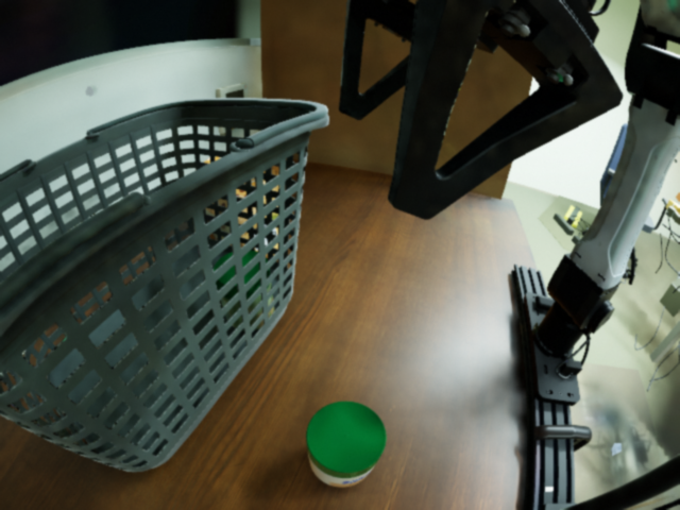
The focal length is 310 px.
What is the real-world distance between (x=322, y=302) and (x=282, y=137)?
0.288 m

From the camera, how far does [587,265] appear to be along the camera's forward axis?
0.840 ft

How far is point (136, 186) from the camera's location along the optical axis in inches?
14.61

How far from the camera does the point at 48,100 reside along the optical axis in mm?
268

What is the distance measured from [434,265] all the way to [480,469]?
0.364m

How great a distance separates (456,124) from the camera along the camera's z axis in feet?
2.404

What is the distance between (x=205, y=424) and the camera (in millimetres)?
290

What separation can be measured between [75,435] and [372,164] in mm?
894

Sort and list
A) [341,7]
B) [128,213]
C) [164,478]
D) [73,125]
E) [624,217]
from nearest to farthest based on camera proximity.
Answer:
[128,213], [624,217], [164,478], [73,125], [341,7]

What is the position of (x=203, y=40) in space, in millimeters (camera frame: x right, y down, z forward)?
(-333, -522, 566)

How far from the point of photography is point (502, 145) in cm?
7.7

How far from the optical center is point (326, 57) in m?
0.723

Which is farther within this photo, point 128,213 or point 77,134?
point 77,134

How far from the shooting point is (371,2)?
5.09 inches

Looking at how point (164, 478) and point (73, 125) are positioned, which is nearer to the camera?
point (164, 478)

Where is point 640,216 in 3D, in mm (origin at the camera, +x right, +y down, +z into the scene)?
(292, -38, 194)

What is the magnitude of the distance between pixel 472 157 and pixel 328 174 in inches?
31.60
